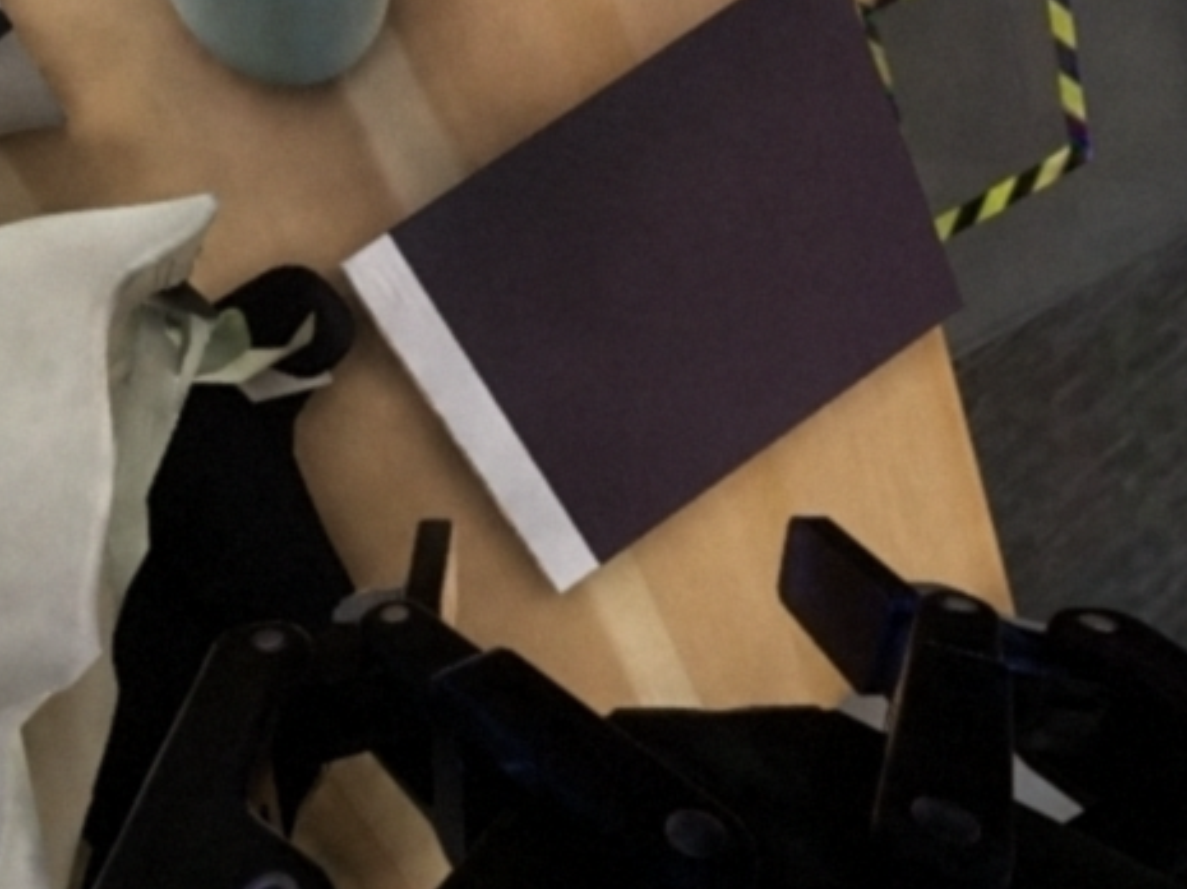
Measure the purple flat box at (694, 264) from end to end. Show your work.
Physical span ≈ 21.0 cm
Endpoints: (446, 430), (900, 127)
Span in the image = √((900 - 446)² + (430 - 127)²) = 546 px
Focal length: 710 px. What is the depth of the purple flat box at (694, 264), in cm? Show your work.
Distance from the camera = focal length · physical span / span in the image = 710 · 21.0 / 546 = 27.3 cm
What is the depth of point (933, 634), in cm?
10.8
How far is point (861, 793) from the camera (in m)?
0.08
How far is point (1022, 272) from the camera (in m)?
1.53
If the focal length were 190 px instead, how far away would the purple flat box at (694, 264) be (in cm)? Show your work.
Distance from the camera = focal length · physical span / span in the image = 190 · 21.0 / 546 = 7.3 cm
